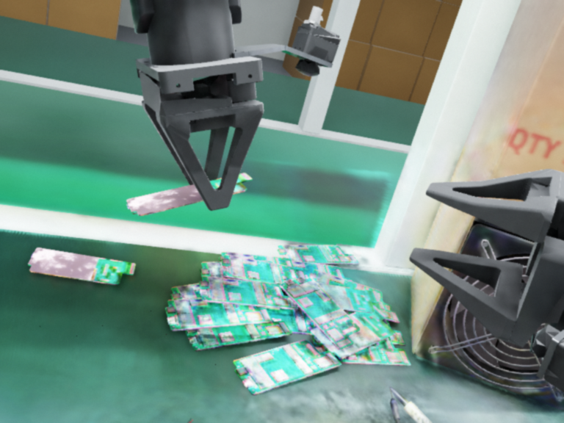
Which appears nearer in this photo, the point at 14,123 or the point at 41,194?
the point at 41,194

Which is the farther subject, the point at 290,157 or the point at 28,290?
the point at 290,157

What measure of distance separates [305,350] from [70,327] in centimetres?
19.7

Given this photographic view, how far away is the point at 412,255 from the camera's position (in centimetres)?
40.4

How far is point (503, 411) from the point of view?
1.710ft

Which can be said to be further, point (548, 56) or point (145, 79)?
point (548, 56)

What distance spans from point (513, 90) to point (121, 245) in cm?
39.7

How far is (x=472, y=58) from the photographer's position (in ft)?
1.939

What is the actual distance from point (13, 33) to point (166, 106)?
3.236 feet

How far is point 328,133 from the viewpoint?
3.691 ft

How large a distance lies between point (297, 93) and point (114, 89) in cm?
45.1

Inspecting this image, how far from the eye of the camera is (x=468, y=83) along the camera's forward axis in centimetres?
60.4

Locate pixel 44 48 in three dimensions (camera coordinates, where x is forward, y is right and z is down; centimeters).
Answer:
(114.5, -46.0, -31.7)

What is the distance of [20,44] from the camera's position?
1126 mm

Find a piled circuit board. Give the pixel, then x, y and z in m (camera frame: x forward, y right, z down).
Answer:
(373,322), at (0.570, 0.088, 0.107)

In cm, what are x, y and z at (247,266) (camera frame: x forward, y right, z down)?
(59.8, -3.5, 5.6)

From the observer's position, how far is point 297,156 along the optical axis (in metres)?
0.978

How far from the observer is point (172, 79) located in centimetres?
34.8
